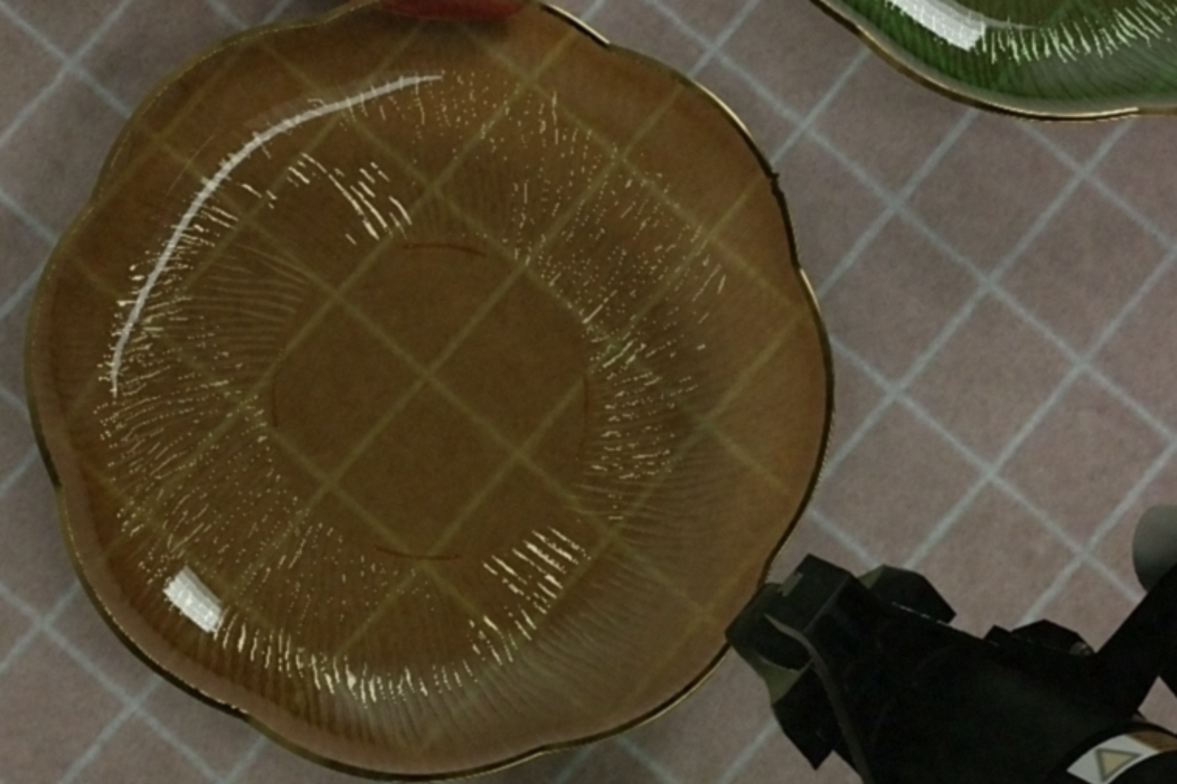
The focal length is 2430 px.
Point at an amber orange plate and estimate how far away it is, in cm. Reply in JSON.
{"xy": [468, 469], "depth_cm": 78.2}
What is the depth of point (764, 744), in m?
0.769
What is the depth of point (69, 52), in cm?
80.6
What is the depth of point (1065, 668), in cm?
60.5
